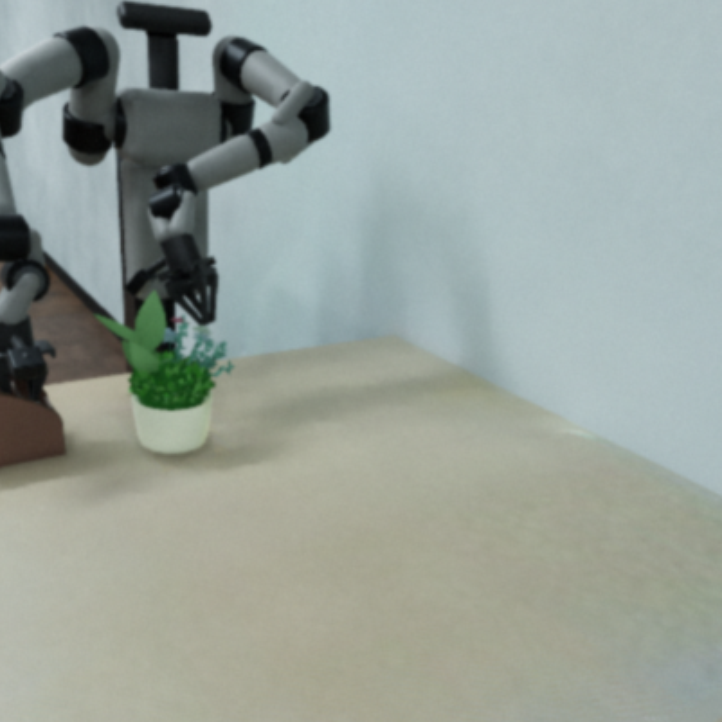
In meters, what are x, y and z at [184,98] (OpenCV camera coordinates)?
(-0.347, -0.504, 1.307)

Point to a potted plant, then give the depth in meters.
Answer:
[157,391], 0.943 meters

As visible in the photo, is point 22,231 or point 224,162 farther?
point 224,162

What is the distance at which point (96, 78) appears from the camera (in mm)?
1186

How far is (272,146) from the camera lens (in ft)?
3.851

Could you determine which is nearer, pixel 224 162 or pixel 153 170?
pixel 224 162

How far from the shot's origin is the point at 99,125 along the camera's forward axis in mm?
1259

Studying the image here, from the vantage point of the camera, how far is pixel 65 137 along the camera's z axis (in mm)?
1275

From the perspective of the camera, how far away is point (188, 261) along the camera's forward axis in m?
1.058

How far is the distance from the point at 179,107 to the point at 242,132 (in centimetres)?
16.4

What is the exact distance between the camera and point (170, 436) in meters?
0.966

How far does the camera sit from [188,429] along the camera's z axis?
3.190ft

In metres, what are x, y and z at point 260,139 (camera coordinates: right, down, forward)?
(-0.179, -0.375, 1.165)

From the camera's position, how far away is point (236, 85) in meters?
1.358

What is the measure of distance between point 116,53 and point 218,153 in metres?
0.286

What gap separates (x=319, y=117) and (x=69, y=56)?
433 mm

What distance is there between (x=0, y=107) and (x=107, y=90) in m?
0.281

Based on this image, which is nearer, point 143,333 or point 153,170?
point 143,333
